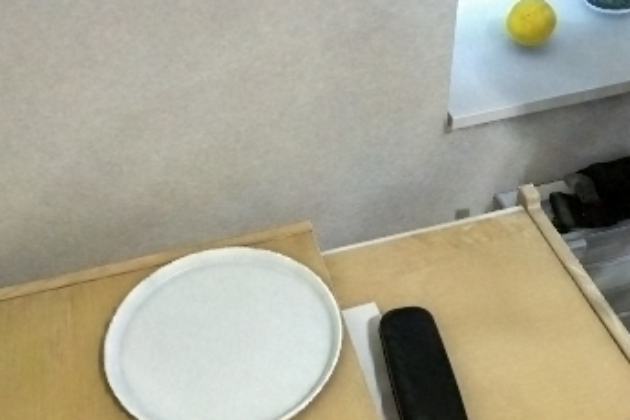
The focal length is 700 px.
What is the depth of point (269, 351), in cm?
77.1
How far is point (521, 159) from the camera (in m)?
1.04
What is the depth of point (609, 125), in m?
1.03
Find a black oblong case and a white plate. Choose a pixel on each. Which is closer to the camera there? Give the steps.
Black oblong case: at (428, 395), depth ≈ 72.3 cm
White plate: at (236, 315), depth ≈ 80.9 cm
Comparison: 72.3 < 80.9
Answer: black oblong case
